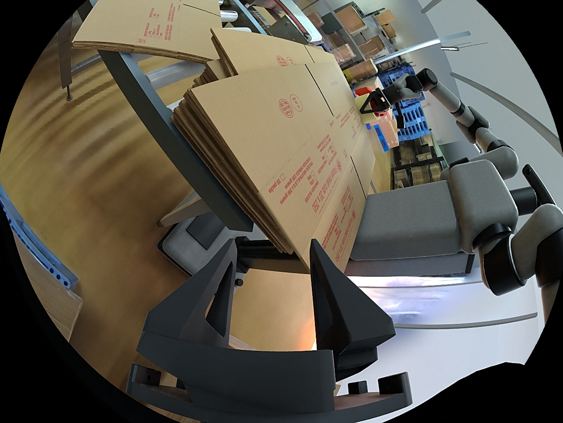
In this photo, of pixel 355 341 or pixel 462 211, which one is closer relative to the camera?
pixel 355 341

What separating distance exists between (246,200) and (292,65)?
10.34 inches

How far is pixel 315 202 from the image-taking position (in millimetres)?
289

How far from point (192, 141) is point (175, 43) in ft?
0.796

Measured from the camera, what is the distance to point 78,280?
1.759 ft

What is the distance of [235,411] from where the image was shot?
1.38 inches

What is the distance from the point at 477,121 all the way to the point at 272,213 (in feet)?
2.514

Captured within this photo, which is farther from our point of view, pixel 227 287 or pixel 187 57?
pixel 187 57

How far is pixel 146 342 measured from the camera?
1.91 inches

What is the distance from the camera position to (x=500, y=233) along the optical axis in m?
0.184

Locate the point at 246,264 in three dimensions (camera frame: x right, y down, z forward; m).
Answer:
(-0.175, 0.262, 0.943)

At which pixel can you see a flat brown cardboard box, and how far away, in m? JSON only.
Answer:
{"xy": [169, 53], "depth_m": 0.265}

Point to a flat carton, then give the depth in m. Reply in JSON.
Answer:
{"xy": [217, 65], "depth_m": 0.198}

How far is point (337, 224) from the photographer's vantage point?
0.338 meters

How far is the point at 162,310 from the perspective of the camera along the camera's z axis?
61 mm

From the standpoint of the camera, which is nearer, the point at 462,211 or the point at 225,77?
the point at 225,77

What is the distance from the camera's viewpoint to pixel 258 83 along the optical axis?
0.222m

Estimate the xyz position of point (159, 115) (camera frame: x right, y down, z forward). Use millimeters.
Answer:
(-212, -167, 273)

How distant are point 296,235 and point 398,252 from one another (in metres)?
0.276
